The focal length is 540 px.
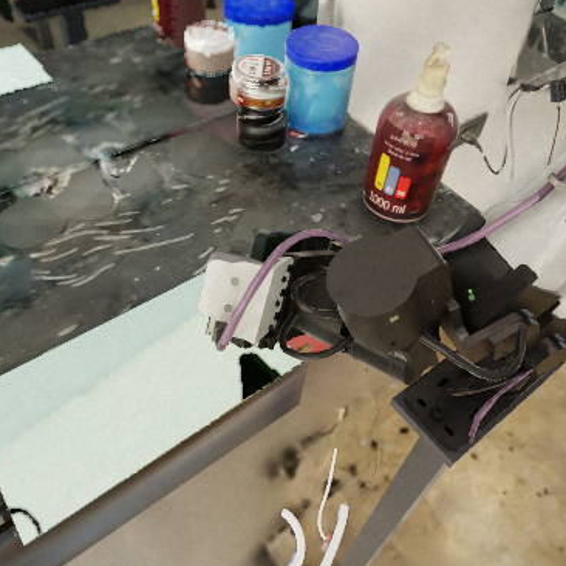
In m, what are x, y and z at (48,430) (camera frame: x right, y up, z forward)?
(-0.218, -0.137, 0.509)

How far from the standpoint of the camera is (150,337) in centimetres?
57.9

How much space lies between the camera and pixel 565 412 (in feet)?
5.613

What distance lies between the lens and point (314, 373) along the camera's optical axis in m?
1.755

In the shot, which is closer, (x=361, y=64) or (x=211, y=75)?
(x=211, y=75)

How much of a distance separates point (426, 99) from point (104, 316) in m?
0.442

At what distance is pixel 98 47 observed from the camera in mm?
649

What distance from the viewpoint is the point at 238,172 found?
76.9 cm

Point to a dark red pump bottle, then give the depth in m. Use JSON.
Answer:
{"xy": [392, 172], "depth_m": 0.664}

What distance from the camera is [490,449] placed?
1620mm

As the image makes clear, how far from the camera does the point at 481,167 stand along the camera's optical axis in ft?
5.389

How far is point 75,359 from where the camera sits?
0.557 meters

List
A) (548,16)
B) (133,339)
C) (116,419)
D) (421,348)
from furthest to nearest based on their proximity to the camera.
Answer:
(548,16) → (133,339) → (116,419) → (421,348)

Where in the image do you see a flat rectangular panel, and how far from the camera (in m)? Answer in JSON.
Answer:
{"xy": [121, 426], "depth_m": 0.517}

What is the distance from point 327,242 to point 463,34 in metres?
0.899

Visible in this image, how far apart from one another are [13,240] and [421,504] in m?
1.289

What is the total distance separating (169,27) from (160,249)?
298 mm

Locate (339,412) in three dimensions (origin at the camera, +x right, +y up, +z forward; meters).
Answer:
(0.173, -0.394, 1.672)

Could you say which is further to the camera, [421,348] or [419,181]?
[419,181]
